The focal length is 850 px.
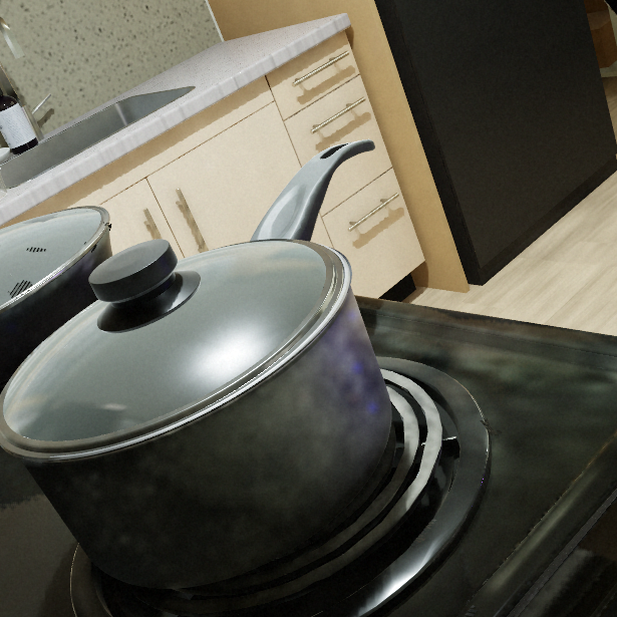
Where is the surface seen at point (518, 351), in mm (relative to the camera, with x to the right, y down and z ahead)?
(117, 24, 484)

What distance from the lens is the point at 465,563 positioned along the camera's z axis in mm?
364

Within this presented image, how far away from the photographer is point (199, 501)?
36.0 cm

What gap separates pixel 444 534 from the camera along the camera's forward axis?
0.375 metres

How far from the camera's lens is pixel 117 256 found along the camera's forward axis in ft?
1.379

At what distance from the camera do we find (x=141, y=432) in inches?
13.59

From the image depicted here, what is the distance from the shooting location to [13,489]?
56.2 centimetres

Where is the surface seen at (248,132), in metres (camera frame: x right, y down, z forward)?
(-0.149, -0.431, 2.078)

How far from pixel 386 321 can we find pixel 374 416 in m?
0.160

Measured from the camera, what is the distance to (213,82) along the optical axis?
6.617ft

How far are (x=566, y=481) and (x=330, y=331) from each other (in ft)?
0.408

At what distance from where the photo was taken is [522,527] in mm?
371

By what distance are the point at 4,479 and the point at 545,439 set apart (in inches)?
14.43
